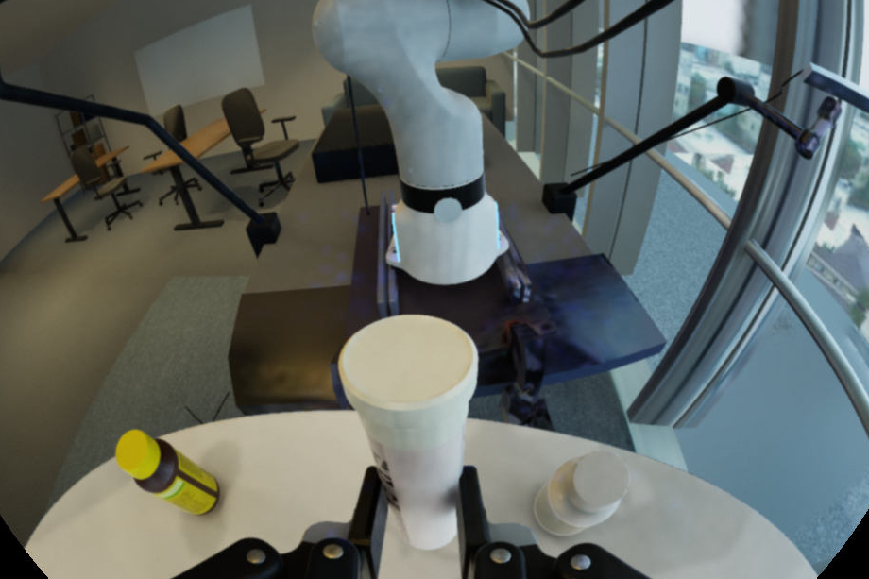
Question: Should the arm shift up or down, in the image from its camera, to be aimed at the yellow-capped bottle @ x=178, y=485? Answer in a sentence.
Answer: To point straight at the yellow-capped bottle @ x=178, y=485, the robot's hand shifts in its camera picture down.

Question: In this picture, the yellow-capped bottle @ x=178, y=485 is left of the gripper or right? Answer in a sentence.
Answer: In the photo, the yellow-capped bottle @ x=178, y=485 is found to the left of the gripper.

Question: If the gripper moves 150 millimeters in the direction it points, is it still short of the yellow-capped bottle @ x=178, y=485, or not? Answer yes or no.
Answer: no

